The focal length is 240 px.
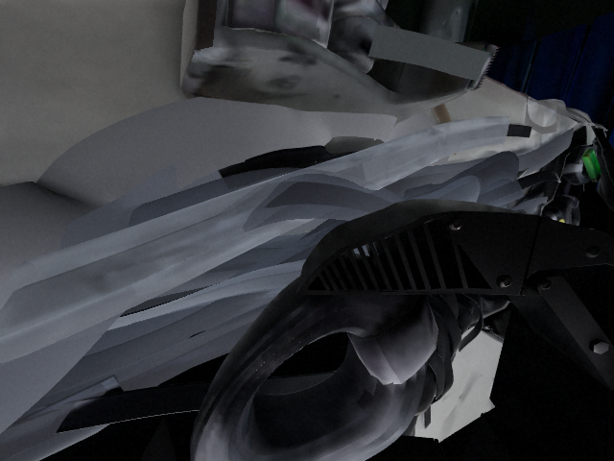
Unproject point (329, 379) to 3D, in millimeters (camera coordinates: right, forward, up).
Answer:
(10, 111, -69)

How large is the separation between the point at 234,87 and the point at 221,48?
0.163 ft

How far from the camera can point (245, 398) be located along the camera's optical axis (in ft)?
0.24

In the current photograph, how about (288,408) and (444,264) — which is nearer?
(444,264)

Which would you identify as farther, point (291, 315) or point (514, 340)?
point (514, 340)

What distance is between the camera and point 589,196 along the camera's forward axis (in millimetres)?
664

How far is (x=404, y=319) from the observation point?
0.08 meters

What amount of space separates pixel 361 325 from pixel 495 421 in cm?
4.6

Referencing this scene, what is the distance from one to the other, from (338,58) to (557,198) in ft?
2.21

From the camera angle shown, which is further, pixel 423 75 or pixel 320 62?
pixel 423 75

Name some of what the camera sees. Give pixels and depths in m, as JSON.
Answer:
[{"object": "translucent grey strips", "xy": [153, 253], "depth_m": 0.137}]

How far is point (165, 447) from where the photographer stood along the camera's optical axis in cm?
7.3

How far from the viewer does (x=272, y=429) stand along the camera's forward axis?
0.293 ft

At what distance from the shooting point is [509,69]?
1131 mm

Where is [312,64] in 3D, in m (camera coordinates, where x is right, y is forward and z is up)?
(0.003, 0.135, 0.093)

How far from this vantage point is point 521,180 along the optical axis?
403 millimetres

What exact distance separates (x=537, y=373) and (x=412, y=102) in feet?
0.65

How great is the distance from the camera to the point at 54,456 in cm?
15.8
